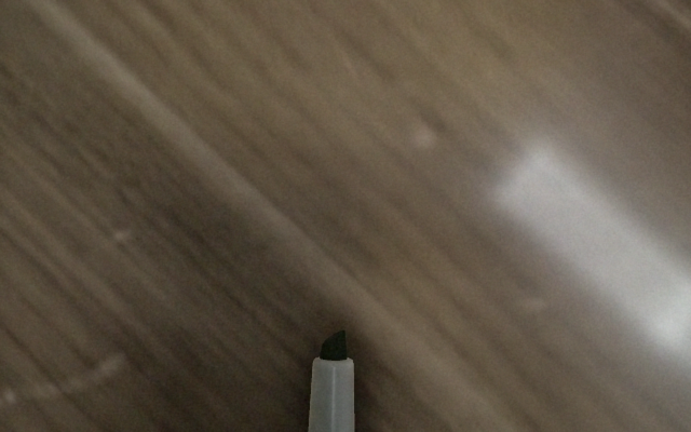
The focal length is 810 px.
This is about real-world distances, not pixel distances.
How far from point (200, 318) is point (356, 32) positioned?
68 mm

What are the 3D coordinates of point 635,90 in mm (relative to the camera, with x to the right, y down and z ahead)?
(56, -24, 156)

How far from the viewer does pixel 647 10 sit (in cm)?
15.6

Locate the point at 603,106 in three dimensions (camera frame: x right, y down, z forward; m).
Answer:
(0.050, -0.021, 0.157)

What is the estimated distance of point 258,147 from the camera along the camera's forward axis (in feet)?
0.553

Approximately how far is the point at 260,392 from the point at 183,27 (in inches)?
3.10

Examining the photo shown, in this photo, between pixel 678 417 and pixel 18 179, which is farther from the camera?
pixel 18 179

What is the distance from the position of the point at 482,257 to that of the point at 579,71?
41mm

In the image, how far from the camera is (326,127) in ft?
0.545

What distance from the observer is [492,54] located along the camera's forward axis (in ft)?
0.527

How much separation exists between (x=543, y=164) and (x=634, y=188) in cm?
1.8

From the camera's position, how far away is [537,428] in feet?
0.519

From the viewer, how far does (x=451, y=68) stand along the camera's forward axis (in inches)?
6.37

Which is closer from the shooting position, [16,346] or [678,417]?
[678,417]

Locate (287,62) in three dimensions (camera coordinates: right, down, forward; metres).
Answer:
(-0.012, -0.032, 0.168)

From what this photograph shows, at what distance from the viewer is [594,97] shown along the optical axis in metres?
0.157

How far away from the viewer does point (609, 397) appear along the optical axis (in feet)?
0.511

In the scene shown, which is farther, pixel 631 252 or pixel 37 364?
pixel 37 364

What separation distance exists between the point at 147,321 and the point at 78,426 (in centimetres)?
2.8

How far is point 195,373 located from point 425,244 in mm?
56

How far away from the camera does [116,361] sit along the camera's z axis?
173 millimetres
